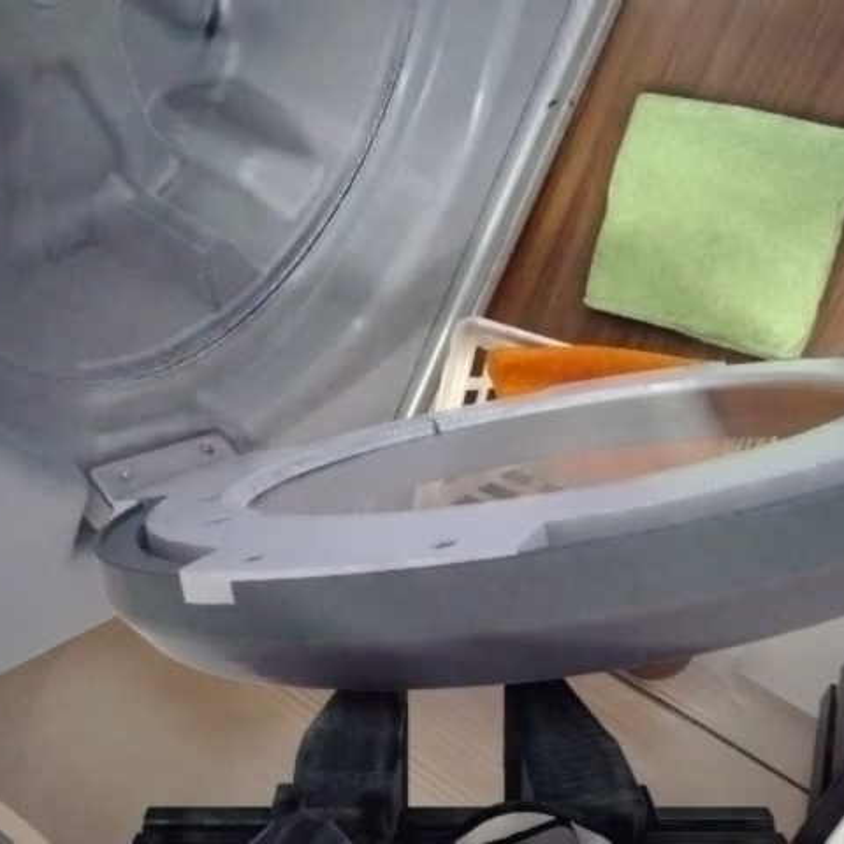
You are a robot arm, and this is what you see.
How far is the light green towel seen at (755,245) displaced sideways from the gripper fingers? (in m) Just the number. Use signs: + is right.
0.141
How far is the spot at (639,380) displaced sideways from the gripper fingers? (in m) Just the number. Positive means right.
0.072
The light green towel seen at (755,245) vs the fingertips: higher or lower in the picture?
higher
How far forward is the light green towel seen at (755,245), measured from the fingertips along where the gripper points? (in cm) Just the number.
26.3
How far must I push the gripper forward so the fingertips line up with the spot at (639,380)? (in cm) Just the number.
17.3
